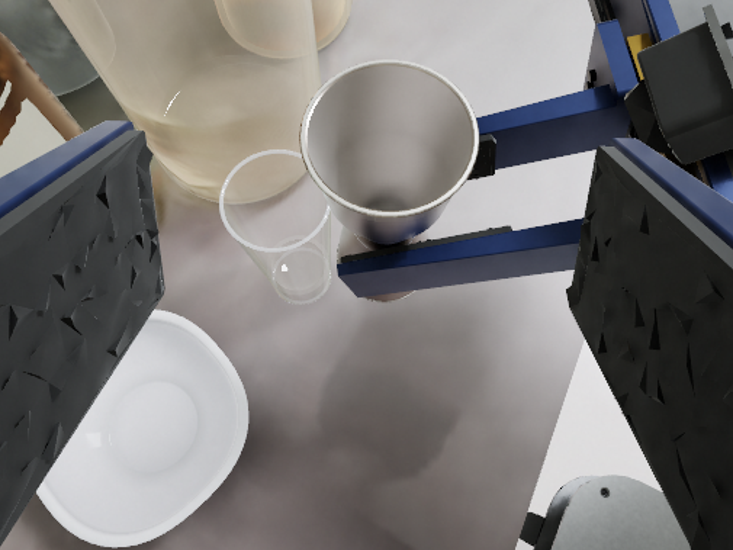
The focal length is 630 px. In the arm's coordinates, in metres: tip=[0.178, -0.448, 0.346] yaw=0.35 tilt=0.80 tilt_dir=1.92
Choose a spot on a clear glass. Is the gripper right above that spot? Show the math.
Clear glass: pixel (276, 241)
Where the gripper would land: (371, 411)
Gap right in the image ≈ -0.055 m
Gap up in the image ≈ 0.086 m
Image right, in the arm's axes = (cos(yaw), sin(yaw)) = (cos(0.35), sin(0.35)) = (0.939, 0.343)
Image up, in the arm's axes = (-sin(yaw), cos(yaw)) = (-0.343, 0.939)
Move = gap right · image right + gap up · image up = -0.055 · (0.939, 0.343) + 0.086 · (-0.343, 0.939) = (-0.081, 0.062) m
New position = tip + move = (0.178, -0.448) + (-0.081, 0.062) = (0.097, -0.386) m
Length of the move = √((-0.081)² + 0.062²) = 0.102 m
Lined up (within 0.02 m)? 0.102 ≥ 0.02, so no
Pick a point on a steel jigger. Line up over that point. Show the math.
Steel jigger: pixel (365, 145)
Where the gripper would land: (371, 411)
Gap right in the image ≈ -0.004 m
Gap up in the image ≈ 0.057 m
Image right, in the arm's axes = (cos(yaw), sin(yaw)) = (cos(0.35), sin(0.35)) = (0.939, 0.343)
Image up, in the arm's axes = (-sin(yaw), cos(yaw)) = (-0.343, 0.939)
Move = gap right · image right + gap up · image up = -0.004 · (0.939, 0.343) + 0.057 · (-0.343, 0.939) = (-0.023, 0.052) m
New position = tip + move = (0.178, -0.448) + (-0.023, 0.052) = (0.155, -0.396) m
Length of the move = √((-0.023)² + 0.052²) = 0.057 m
Lined up before the move (within 0.02 m)? 0.057 ≥ 0.02, so no
